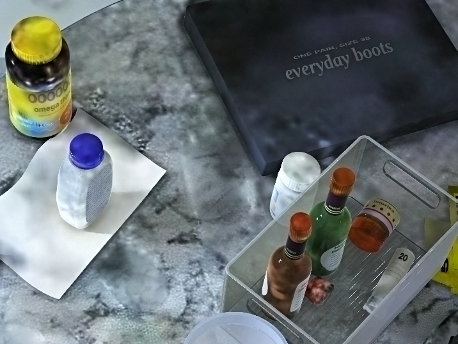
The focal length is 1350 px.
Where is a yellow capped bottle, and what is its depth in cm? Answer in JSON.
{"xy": [52, 103], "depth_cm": 162.1}
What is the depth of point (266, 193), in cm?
165.6
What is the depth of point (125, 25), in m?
1.790
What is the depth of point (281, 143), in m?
1.655
